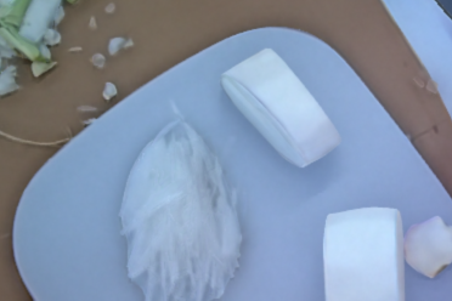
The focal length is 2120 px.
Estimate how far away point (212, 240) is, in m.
1.12
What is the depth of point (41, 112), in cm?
114.2
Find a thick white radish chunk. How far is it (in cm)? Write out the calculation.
Location: (300, 145)
Edge pixels: (241, 61), (321, 157)
Apparent size = √((321 − 241)² + (157 − 61)²) = 125 px
Actual size ≈ 6.5 cm
Distance from the camera = focal length × actual size / apparent size = 2120 × 6.5 / 125 = 110.2 cm
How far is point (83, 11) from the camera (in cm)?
115.3
